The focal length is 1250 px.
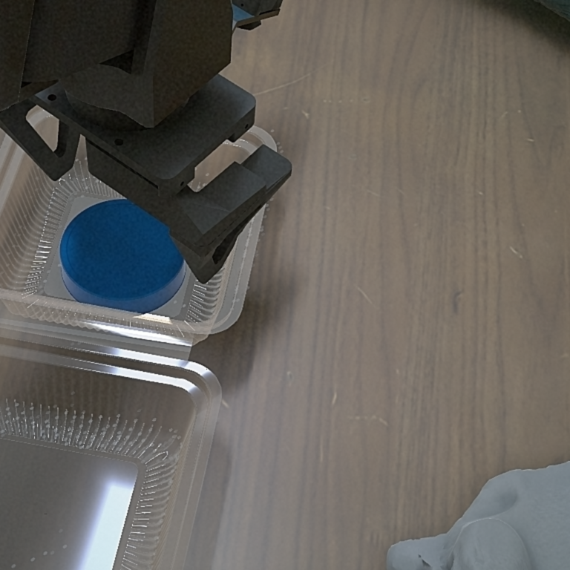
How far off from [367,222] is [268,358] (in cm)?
10.4

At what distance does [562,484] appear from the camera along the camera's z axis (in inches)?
22.02

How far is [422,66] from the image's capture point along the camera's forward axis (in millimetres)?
745

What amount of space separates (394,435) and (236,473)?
79 mm

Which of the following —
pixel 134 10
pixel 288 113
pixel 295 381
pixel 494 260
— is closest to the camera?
pixel 134 10

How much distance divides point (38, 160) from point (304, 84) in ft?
0.572

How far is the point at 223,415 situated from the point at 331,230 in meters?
0.128

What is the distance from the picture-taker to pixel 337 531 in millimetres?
567

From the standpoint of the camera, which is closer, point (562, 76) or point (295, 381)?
point (295, 381)

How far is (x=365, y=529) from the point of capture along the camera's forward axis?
56.9 cm

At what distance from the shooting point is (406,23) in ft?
2.512

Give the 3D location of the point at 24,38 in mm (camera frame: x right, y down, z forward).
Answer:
(-89, -84, 428)

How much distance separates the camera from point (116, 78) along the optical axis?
51.2 centimetres

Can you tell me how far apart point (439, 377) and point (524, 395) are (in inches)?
1.67

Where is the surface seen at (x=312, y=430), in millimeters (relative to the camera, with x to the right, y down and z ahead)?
(13, 70, 596)

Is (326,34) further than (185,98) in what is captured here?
Yes

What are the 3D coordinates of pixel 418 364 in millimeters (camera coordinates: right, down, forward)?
(66, 39, 623)

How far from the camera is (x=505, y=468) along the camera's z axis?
0.592 m

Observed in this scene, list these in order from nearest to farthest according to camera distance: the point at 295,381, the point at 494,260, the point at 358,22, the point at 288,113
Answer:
the point at 295,381, the point at 494,260, the point at 288,113, the point at 358,22

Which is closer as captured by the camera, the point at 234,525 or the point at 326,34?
the point at 234,525

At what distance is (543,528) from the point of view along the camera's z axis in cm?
53.5

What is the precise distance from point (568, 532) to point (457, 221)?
0.667 ft

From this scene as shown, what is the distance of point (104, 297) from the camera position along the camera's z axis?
2.004 ft
